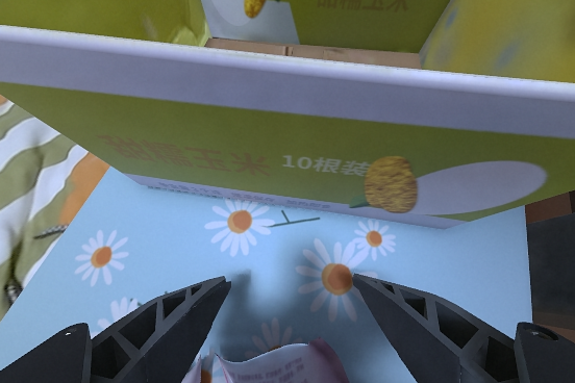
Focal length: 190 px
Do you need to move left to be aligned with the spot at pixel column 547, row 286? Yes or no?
No
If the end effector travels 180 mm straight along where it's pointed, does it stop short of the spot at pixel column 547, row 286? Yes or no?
No
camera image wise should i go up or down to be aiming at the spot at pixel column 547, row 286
Down
